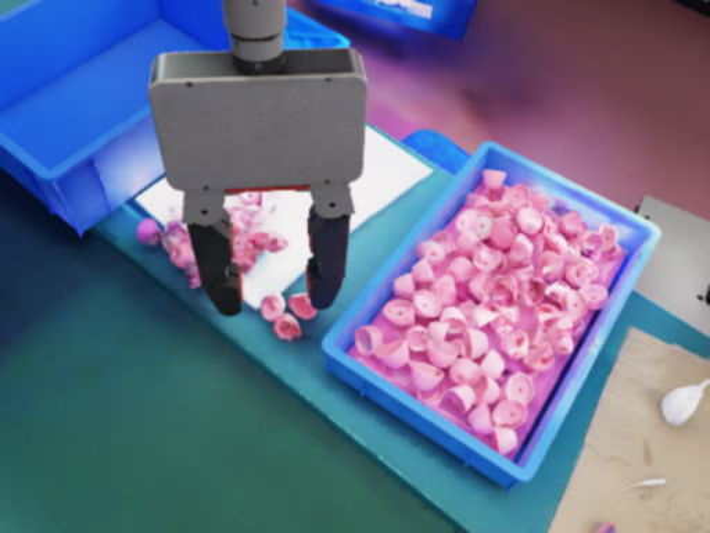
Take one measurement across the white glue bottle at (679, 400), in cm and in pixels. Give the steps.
True size ≈ 3.1 cm
Edge pixels: (671, 392), (691, 412)
Size in the image = √((691 − 671)² + (412 − 392)²) = 28 px
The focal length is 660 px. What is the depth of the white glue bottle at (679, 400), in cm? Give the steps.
Distance = focal length × true size ÷ size in the image = 660 × 3.1 ÷ 28 = 73.1 cm
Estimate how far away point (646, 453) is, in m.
0.760
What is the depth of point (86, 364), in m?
0.811
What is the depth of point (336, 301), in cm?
85.2
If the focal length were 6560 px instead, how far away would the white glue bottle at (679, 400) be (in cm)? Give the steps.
Distance = focal length × true size ÷ size in the image = 6560 × 3.1 ÷ 28 = 726.3 cm
